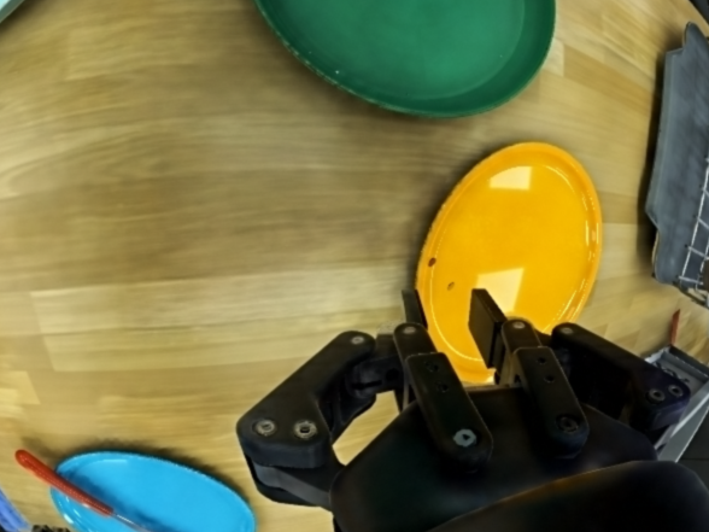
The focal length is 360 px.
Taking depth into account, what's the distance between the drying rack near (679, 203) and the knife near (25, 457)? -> 60.9 centimeters
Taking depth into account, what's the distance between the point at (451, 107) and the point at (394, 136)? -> 3.5 centimeters
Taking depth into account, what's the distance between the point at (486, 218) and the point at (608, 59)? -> 18.6 centimeters
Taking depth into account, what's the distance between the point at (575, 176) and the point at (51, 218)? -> 32.9 centimeters
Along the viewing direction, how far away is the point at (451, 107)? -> 17.3 centimeters
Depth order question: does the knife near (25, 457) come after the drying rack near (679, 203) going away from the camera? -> no
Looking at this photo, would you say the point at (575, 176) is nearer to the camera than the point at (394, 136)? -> no
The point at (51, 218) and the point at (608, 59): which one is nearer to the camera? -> the point at (51, 218)
